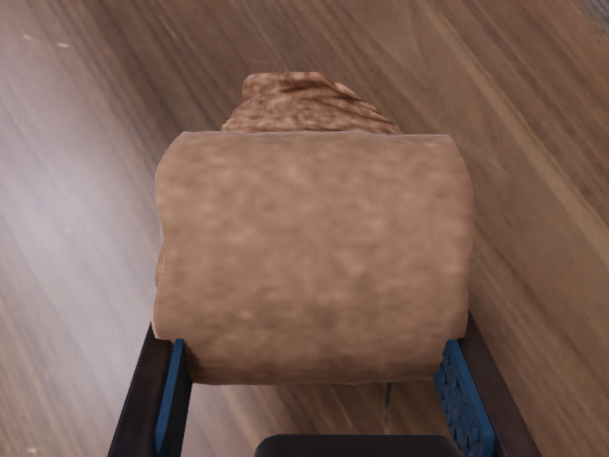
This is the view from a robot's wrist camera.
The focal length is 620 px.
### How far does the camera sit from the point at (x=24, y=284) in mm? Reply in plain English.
268 millimetres from the camera.

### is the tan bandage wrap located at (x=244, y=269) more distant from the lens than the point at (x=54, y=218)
no

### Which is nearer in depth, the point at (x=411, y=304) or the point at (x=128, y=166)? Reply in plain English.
Should be the point at (x=411, y=304).

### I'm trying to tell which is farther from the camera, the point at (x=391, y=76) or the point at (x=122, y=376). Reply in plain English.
That would be the point at (x=391, y=76).

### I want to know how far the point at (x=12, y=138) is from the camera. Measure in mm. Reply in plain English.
The point at (x=12, y=138) sits about 285 millimetres away.

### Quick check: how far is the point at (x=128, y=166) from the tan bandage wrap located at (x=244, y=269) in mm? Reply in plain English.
Around 163 millimetres, point to point.

